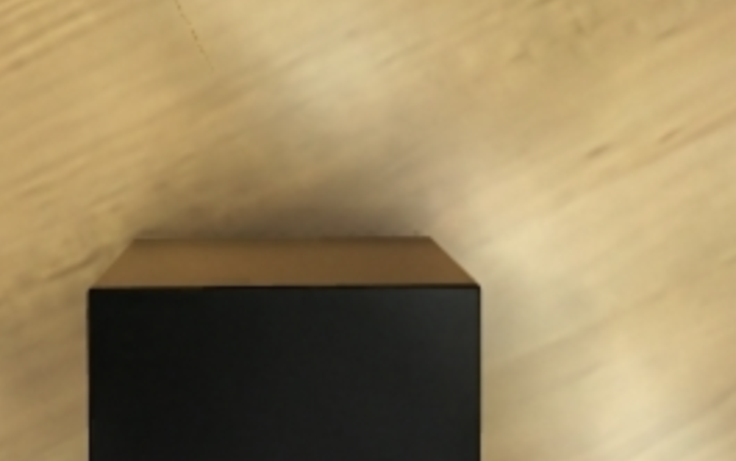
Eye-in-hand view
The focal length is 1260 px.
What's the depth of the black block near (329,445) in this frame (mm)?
~213 millimeters
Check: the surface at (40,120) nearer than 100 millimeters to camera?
No
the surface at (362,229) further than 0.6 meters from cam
No
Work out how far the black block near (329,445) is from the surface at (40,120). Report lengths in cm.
~10.5 centimeters
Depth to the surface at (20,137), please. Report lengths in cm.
~27.0 centimeters
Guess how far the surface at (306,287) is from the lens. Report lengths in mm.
~210 millimeters
